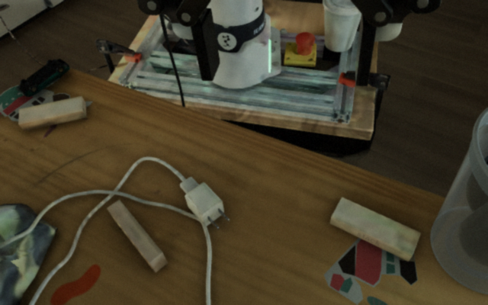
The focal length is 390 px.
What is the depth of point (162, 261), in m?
0.353
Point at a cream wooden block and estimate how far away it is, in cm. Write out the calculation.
Pixel: (49, 113)
Endpoints: (49, 102), (54, 124)
Span in pixels = sqrt((54 - 49)^2 + (124 - 102)^2) = 23 px
Real span ≈ 2.7 cm
Depth = focal length * real span / span in pixels = 390 * 2.7 / 23 = 45.8 cm
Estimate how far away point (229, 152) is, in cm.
44.0
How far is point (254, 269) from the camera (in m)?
0.355
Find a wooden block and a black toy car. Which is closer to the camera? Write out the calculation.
Wooden block: pixel (360, 221), depth ≈ 36.3 cm
Black toy car: pixel (47, 76), depth ≈ 51.2 cm
Depths: 36.3 < 51.2
Closer to the camera: wooden block
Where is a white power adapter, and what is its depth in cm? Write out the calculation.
Pixel: (200, 199)
Endpoints: (197, 216), (219, 197)
Span in pixels = sqrt((219 - 197)^2 + (216 - 197)^2) = 29 px
Real span ≈ 2.9 cm
Depth = focal length * real span / span in pixels = 390 * 2.9 / 29 = 39.0 cm
